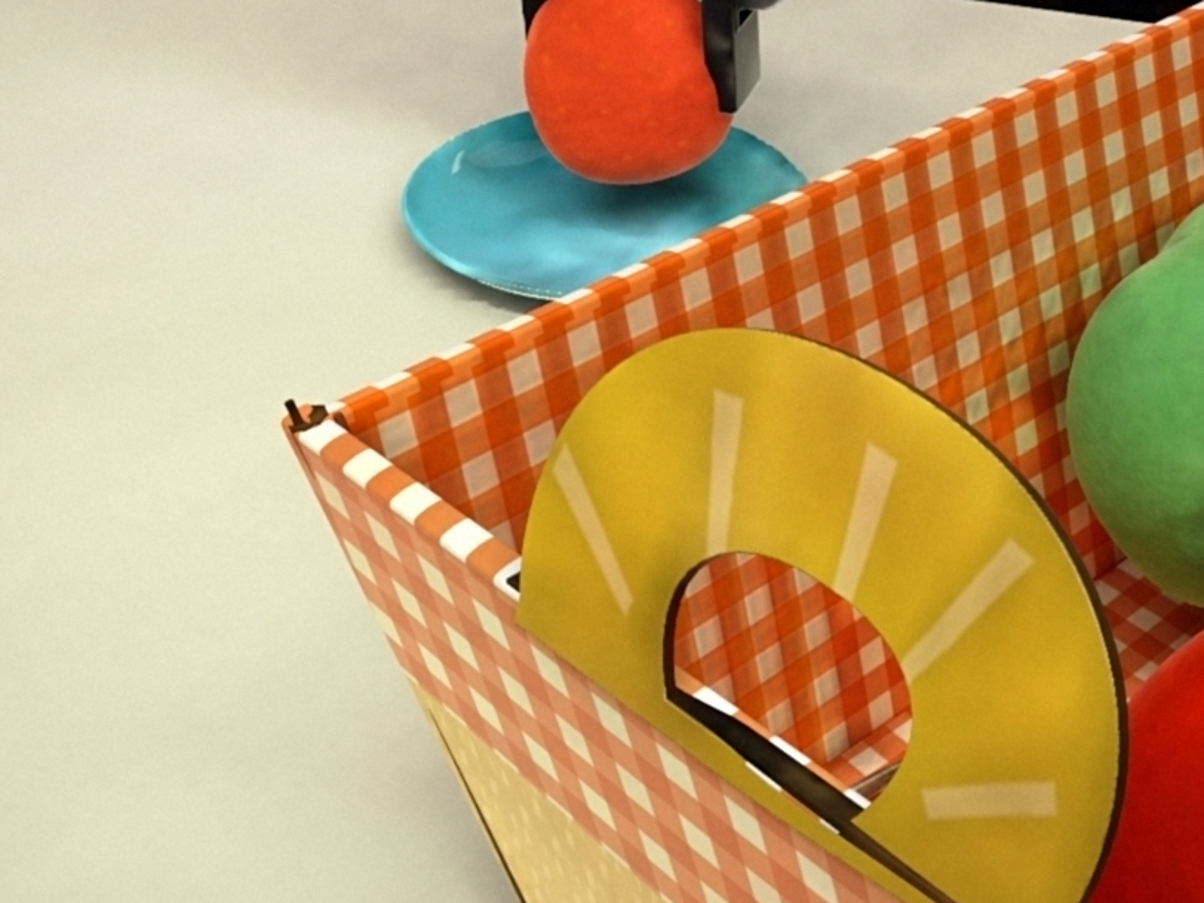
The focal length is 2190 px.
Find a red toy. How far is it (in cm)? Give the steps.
Location: (608, 43)
Edge pixels: (527, 102), (702, 52)
Apparent span = √((702 - 527)² + (102 - 52)²) = 182 px
Actual span ≈ 4.2 cm
Distance = focal length × actual span / apparent span = 2190 × 4.2 / 182 = 50.5 cm
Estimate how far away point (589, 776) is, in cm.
26.4
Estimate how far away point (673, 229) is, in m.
0.53
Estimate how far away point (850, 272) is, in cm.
34.0
